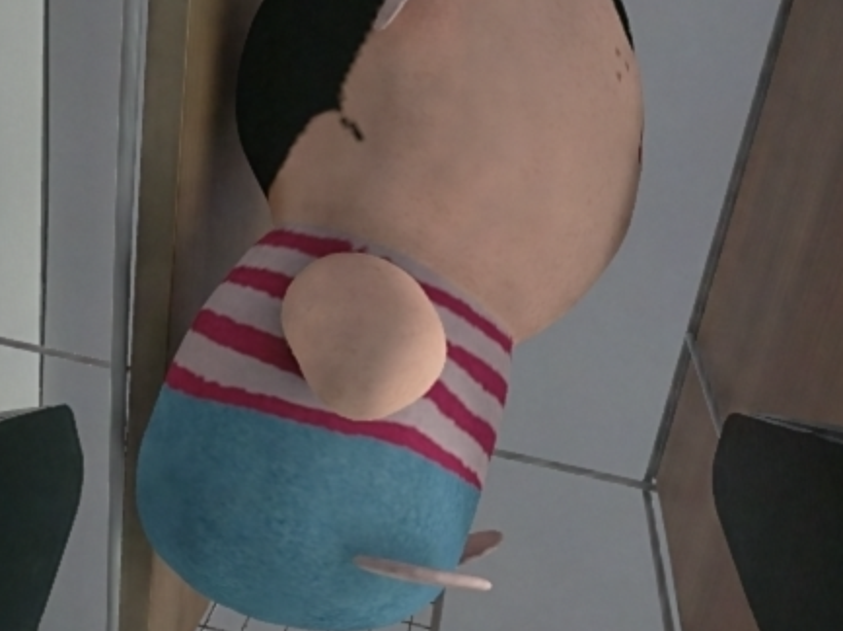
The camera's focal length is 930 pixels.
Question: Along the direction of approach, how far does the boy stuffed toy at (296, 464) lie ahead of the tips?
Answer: The axial distance from the jaws to the boy stuffed toy at (296, 464) is 37 mm.

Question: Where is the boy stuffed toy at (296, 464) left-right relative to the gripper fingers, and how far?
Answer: For the fingers to line up with the boy stuffed toy at (296, 464), the hand should shift 19 mm left.

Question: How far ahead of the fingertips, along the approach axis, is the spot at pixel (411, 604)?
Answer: Only counting the approach direction, the spot at pixel (411, 604) is forward of the fingertip plane by 32 mm.

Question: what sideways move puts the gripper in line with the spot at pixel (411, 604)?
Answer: With respect to the gripper tips, the lateral displacement of the spot at pixel (411, 604) is 3 mm right.

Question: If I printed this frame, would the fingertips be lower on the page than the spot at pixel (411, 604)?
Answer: No.

